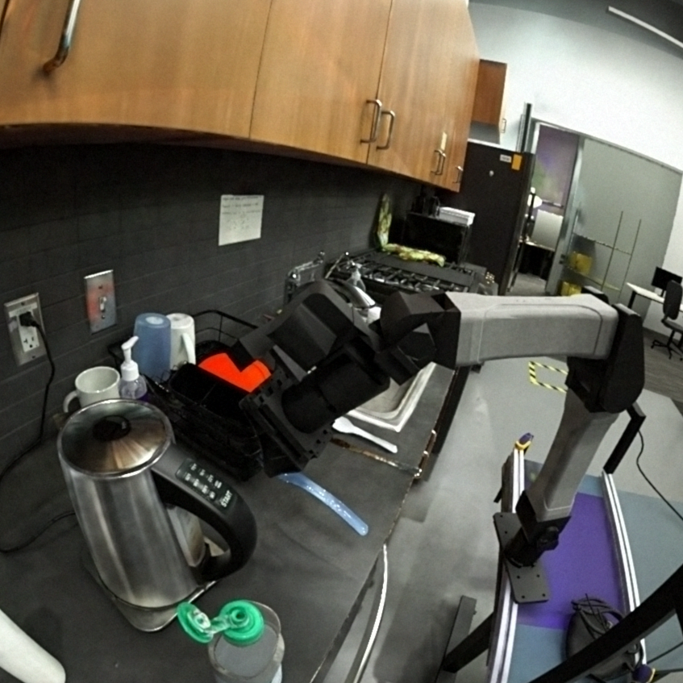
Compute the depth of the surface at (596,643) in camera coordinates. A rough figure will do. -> 0.20 m
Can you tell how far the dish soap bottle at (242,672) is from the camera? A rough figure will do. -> 0.17 m
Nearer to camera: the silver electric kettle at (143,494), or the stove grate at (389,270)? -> the silver electric kettle
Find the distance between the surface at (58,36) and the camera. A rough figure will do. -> 0.17 m
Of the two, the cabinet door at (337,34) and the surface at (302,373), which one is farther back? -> the cabinet door at (337,34)
